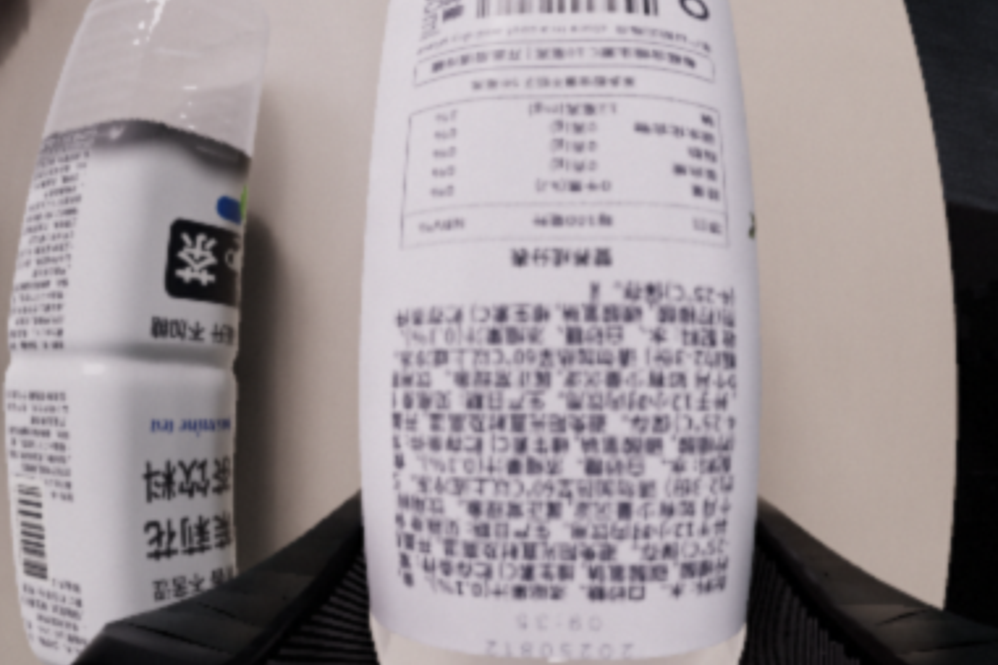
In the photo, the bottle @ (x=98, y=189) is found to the left of the gripper.
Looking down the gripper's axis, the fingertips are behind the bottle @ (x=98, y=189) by 0.4in.
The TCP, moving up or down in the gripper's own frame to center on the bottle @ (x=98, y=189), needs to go 2.8in up.
